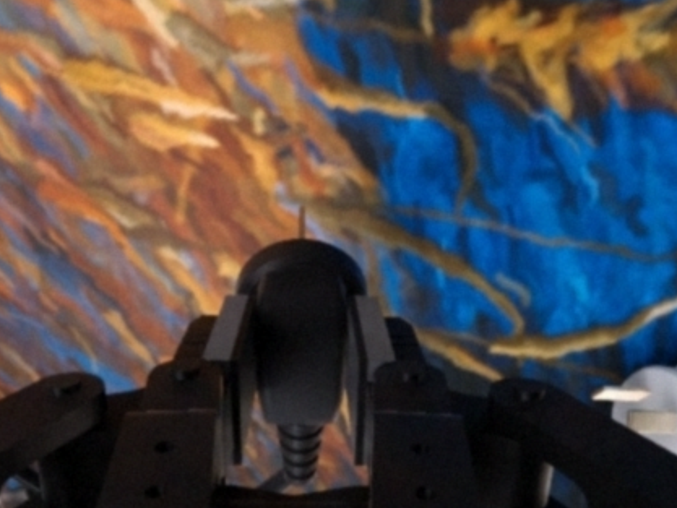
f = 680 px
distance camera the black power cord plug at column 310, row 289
Approximately 5.9 inches.
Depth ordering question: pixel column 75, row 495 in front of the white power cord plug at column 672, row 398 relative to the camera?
Yes.
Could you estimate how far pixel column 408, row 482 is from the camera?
Approximately 3.0 inches.
